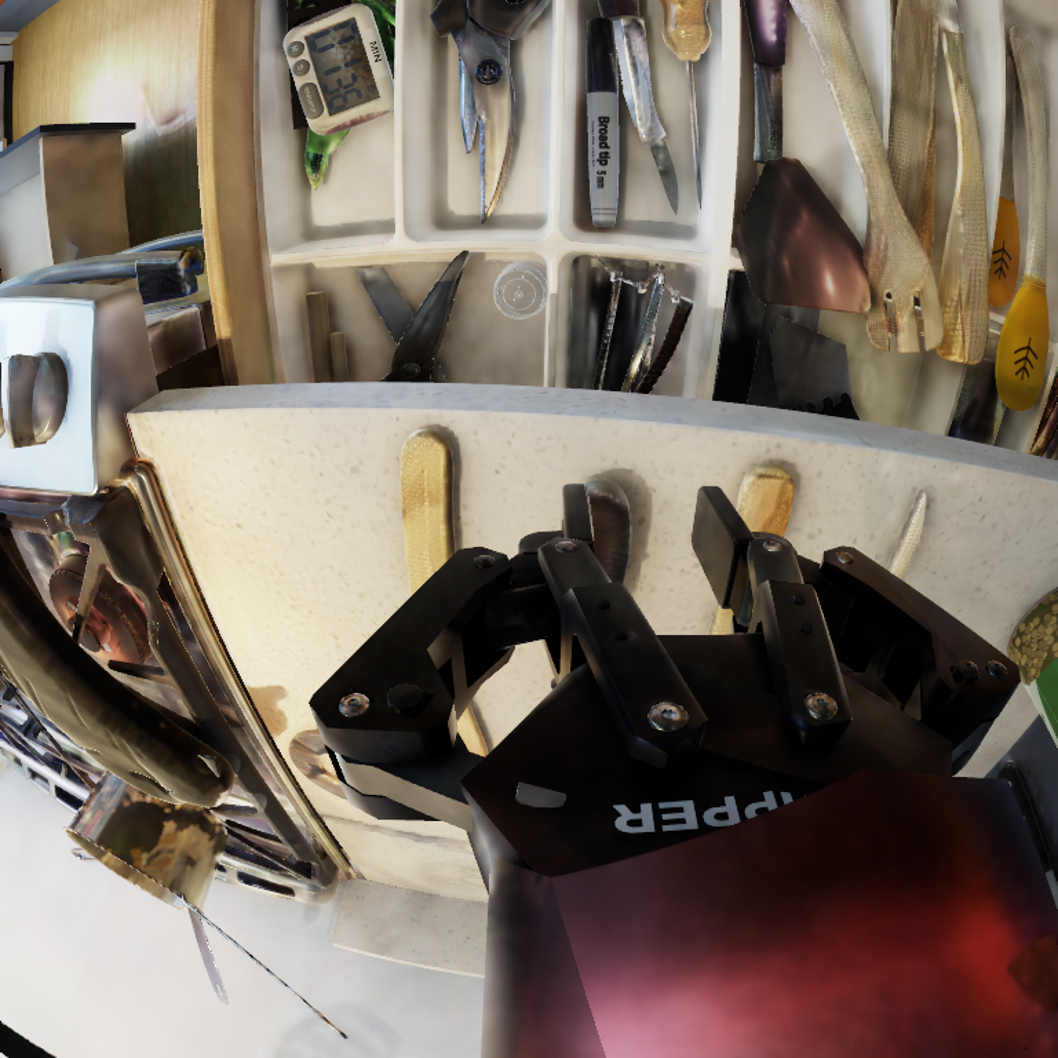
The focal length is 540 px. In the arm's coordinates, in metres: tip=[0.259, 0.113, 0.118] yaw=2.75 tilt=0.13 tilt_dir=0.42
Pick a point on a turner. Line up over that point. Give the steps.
Turner: at (772, 248)
Spot straight below the gripper: (629, 435)
Gap right in the picture ≈ 0.086 m
Gap up in the picture ≈ 0.080 m
Picture right, in the arm's axes = (cos(yaw), sin(yaw)) = (cos(2.75), sin(2.75)) = (-0.924, 0.382)
Picture up, in the arm's axes = (-sin(yaw), cos(yaw)) = (-0.382, -0.924)
Move = gap right × picture right + gap up × picture up = 0.086 × (-0.924, 0.382) + 0.080 × (-0.382, -0.924) = (-0.110, -0.041) m
New position = tip + move = (0.259, 0.113) + (-0.110, -0.041) = (0.149, 0.072) m
Distance to move = √((-0.110)² + (-0.041)²) = 0.117 m
Lined up before the move (within 0.02 m)? 0.117 ≥ 0.02, so no
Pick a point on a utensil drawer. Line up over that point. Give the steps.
Utensil drawer: at (222, 121)
Spot straight below the gripper: (629, 435)
Gap right in the picture ≈ -0.228 m
Gap up in the picture ≈ 0.169 m
Picture right, in the arm's axes = (cos(yaw), sin(yaw)) = (cos(2.75), sin(2.75)) = (-0.924, 0.382)
Picture up, in the arm's axes = (-sin(yaw), cos(yaw)) = (-0.382, -0.924)
Move = gap right × picture right + gap up × picture up = -0.228 × (-0.924, 0.382) + 0.169 × (-0.382, -0.924) = (0.146, -0.243) m
New position = tip + move = (0.259, 0.113) + (0.146, -0.243) = (0.405, -0.130) m
Distance to move = √(0.146² + (-0.243)²) = 0.283 m
Lined up before the move (within 0.02 m)? 0.283 ≥ 0.02, so no
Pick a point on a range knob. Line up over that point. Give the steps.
Range knob: at (46, 391)
Spot straight below the gripper: (629, 435)
Gap right in the picture ≈ -0.303 m
Gap up in the picture ≈ 0.040 m
Picture right, in the arm's axes = (cos(yaw), sin(yaw)) = (cos(2.75), sin(2.75)) = (-0.924, 0.382)
Picture up, in the arm's axes = (-sin(yaw), cos(yaw)) = (-0.382, -0.924)
Move = gap right × picture right + gap up × picture up = -0.303 × (-0.924, 0.382) + 0.040 × (-0.382, -0.924) = (0.265, -0.153) m
New position = tip + move = (0.259, 0.113) + (0.265, -0.153) = (0.524, -0.040) m
Distance to move = √(0.265² + (-0.153)²) = 0.306 m
Lined up before the move (within 0.02 m)? 0.306 ≥ 0.02, so no
